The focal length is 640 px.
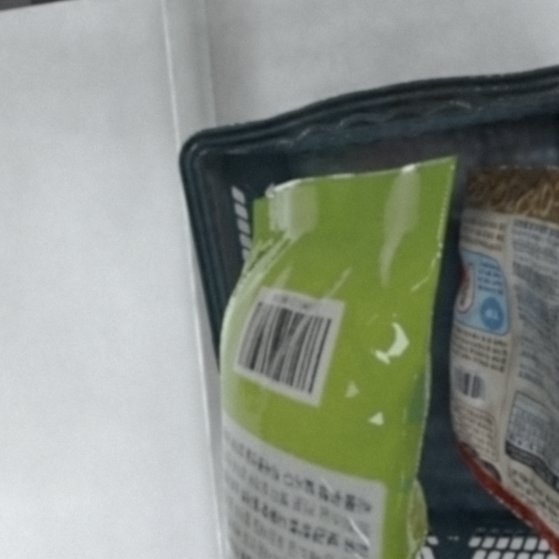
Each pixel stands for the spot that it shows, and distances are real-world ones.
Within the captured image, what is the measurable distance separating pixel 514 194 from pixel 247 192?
0.156 metres

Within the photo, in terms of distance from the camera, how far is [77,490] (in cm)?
57.3

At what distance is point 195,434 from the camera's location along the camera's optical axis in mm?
529

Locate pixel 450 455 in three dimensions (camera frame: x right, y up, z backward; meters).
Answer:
(0.126, -0.130, -0.466)

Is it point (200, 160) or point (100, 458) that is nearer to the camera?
point (200, 160)

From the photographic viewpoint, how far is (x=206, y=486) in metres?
0.535

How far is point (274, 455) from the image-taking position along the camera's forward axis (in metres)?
0.137

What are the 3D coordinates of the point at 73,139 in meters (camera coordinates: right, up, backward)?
(-0.160, 0.108, -0.515)

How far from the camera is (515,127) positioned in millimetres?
419

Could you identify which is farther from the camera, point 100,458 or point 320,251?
point 100,458

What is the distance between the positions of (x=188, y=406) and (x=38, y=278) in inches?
6.51

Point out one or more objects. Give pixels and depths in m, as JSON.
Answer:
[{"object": "green snack bag", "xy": [364, 377], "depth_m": 0.120}, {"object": "white divider strip", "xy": [190, 24], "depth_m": 0.464}]

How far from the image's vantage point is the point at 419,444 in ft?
0.392

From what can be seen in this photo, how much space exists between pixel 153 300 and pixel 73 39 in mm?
205

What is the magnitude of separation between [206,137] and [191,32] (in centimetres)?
19.1

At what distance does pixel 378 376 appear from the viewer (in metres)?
0.116

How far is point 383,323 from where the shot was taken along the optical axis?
0.118 metres

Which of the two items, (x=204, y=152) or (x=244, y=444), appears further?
(x=204, y=152)
